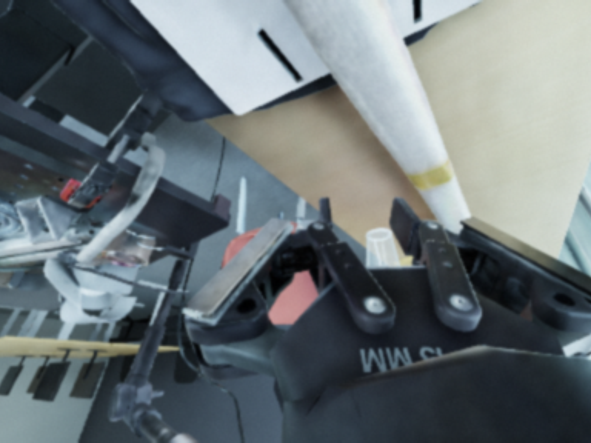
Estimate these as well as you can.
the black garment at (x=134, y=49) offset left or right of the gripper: 21.0cm to the left
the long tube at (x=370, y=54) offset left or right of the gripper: 1.6cm to the right
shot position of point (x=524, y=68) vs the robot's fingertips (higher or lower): higher
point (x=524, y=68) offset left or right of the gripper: 20.8cm to the right
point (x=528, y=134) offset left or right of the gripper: 27.9cm to the right
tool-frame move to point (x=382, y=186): 9.1cm to the right; 8.8cm down; 28.1cm forward
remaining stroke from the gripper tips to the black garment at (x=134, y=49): 16.1cm
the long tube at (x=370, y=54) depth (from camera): 20.2cm
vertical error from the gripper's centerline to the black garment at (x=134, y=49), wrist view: 10.7cm up
